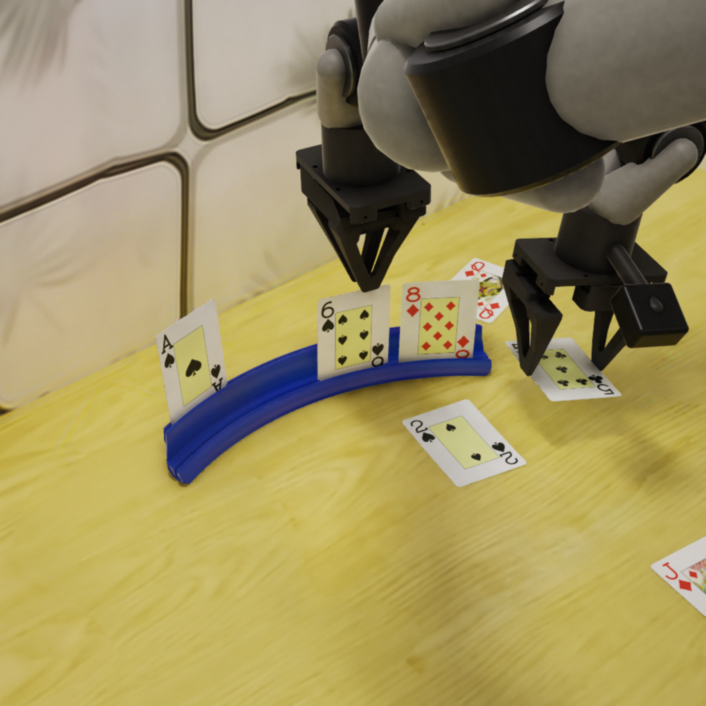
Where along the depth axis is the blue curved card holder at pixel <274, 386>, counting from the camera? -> 1038 mm
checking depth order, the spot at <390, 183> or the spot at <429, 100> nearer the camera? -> the spot at <429, 100>
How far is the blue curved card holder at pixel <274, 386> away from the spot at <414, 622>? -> 256 mm
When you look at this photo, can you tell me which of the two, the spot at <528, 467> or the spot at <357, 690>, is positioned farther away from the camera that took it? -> the spot at <528, 467>
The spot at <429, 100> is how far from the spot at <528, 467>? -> 512 mm
